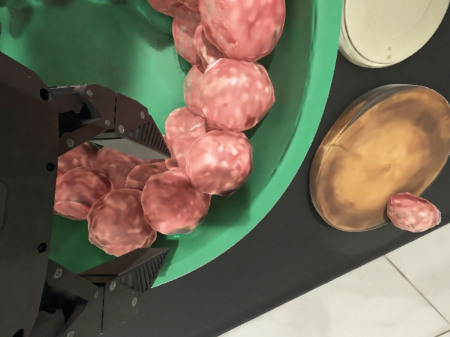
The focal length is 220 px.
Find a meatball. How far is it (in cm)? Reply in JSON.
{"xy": [180, 198], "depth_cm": 20.6}
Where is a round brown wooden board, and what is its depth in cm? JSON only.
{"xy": [351, 188], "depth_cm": 36.0}
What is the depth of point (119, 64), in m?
0.270
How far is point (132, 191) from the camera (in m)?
0.233
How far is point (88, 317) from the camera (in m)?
0.099
